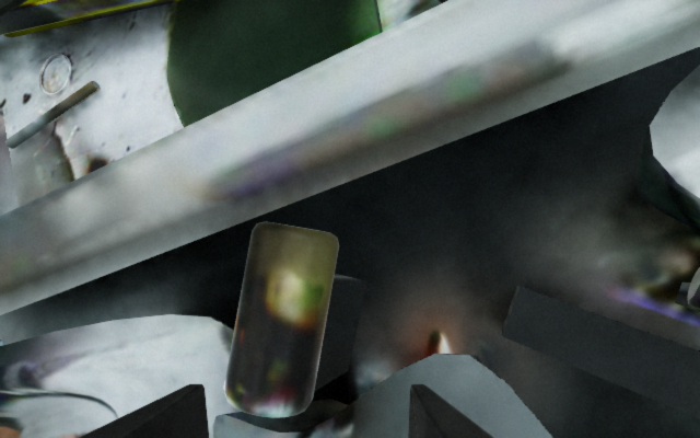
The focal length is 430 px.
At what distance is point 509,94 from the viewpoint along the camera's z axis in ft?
0.154

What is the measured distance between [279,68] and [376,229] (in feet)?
0.275

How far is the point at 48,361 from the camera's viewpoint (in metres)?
0.128

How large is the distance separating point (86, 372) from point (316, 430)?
0.237ft

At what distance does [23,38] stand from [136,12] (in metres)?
0.084

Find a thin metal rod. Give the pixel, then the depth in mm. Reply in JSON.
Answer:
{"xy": [25, 134], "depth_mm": 232}

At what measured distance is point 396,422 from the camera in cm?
10.1

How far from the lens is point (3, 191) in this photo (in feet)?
0.769

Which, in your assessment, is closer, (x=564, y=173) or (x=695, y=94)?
(x=695, y=94)

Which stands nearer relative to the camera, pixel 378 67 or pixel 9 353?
pixel 378 67

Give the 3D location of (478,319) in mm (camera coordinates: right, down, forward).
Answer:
(46, 36, 154)

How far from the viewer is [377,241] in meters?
0.169

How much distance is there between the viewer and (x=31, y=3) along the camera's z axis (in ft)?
0.717

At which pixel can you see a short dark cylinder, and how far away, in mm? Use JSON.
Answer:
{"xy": [264, 341], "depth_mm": 103}

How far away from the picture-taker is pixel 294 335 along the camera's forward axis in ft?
0.340

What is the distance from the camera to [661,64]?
0.145m

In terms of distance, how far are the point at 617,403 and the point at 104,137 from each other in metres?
0.248

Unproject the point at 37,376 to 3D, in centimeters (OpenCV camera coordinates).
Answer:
(-9.3, 4.7, 12.7)

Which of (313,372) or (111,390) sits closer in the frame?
(313,372)
